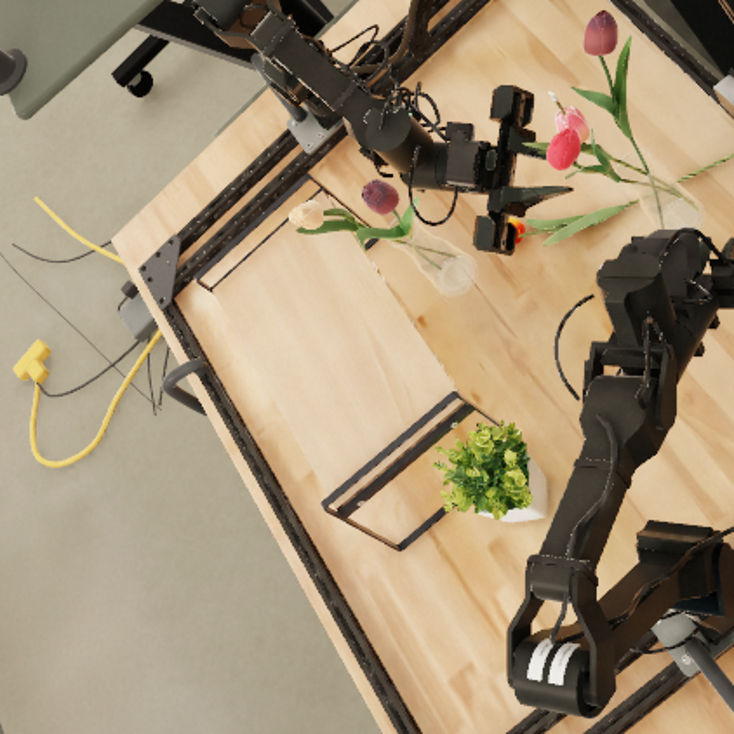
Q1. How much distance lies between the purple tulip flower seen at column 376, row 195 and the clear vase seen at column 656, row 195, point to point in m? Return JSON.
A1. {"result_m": 0.32}

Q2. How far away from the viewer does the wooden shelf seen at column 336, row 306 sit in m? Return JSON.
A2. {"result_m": 1.89}

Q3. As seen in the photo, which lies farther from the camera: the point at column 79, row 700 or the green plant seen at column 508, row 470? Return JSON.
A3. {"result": "point at column 79, row 700"}

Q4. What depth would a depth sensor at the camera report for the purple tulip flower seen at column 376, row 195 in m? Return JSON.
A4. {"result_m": 1.71}

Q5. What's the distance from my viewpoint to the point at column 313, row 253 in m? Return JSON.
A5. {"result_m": 1.94}

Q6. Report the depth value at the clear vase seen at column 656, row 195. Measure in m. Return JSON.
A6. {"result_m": 1.77}

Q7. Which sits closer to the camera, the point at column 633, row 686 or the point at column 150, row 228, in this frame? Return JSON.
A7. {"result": "point at column 633, row 686"}

